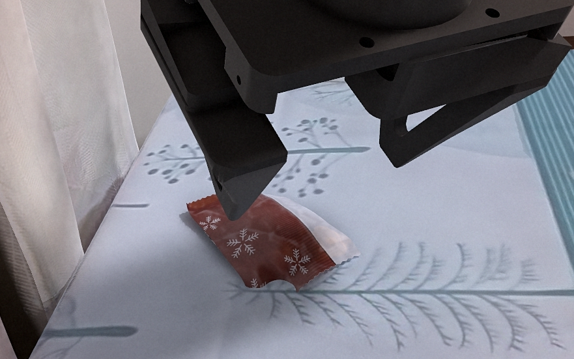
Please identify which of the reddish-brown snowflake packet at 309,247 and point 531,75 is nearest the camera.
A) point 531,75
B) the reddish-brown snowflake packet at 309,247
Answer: A
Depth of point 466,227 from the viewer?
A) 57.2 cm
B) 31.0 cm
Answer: B
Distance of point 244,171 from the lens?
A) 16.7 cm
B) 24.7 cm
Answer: A
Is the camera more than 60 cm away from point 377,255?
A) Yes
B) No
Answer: B
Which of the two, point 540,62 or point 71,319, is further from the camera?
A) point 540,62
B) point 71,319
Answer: B
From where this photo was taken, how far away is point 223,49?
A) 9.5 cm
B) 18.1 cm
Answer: B
